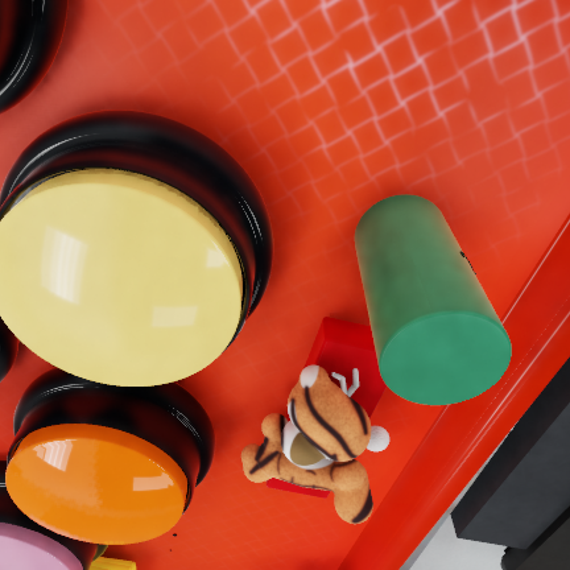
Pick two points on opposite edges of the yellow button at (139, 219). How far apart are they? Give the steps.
Actual size ≈ 8.2 cm
Opposite edges: (87, 379), (173, 118)
Apparent size = sqrt((173 - 87)^2 + (379 - 118)^2) = 275 px
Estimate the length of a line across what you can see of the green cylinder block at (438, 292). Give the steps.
Actual size ≈ 2.9 cm
Opposite edges: (370, 328), (476, 273)
Apparent size = sqrt((476 - 370)^2 + (328 - 273)^2) = 119 px
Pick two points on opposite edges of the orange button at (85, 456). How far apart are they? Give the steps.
Actual size ≈ 8.1 cm
Opposite edges: (10, 447), (208, 471)
Apparent size = sqrt((208 - 10)^2 + (471 - 447)^2) = 199 px
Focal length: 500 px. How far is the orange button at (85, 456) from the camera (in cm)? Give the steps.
Depth = focal length * actual size / apparent size = 500 * 8.1 / 199 = 20.4 cm
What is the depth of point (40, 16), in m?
0.119
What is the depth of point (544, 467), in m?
0.211
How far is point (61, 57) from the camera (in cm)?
13.7
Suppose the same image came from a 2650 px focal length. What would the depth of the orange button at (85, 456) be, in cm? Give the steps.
Depth = focal length * actual size / apparent size = 2650 * 8.1 / 199 = 107.9 cm
